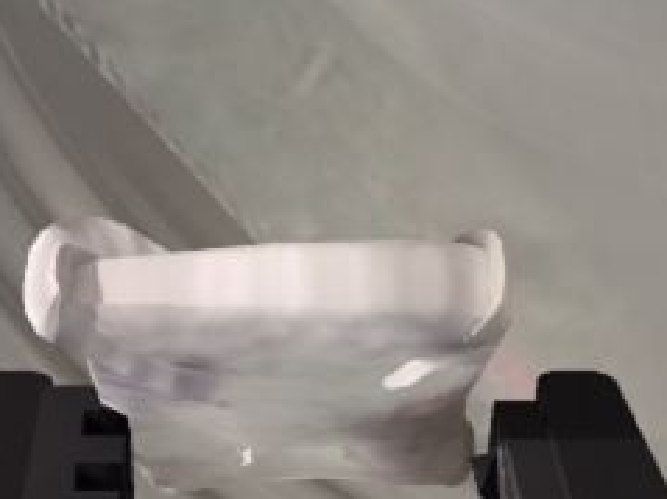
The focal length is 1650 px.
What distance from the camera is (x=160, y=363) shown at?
2.62 inches

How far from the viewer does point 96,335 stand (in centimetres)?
6.3

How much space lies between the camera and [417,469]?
81 mm

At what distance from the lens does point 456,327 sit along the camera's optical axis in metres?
0.062

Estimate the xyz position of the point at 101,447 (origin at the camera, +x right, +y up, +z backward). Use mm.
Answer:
(-10, -9, -72)

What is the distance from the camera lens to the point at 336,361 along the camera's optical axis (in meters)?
0.065

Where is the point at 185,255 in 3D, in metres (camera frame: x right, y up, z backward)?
(-0.006, 0.000, -0.063)

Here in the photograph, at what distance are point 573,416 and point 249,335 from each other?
0.019 meters

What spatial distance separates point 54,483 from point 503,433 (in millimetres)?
20

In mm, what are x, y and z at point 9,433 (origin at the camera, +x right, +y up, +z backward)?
(-14, -8, -73)

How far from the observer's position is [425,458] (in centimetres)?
8.0

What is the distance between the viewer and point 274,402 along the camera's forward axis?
71 millimetres

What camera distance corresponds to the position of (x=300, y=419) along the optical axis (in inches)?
2.87

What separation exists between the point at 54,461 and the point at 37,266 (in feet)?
0.040

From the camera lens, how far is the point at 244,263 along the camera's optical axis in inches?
2.46
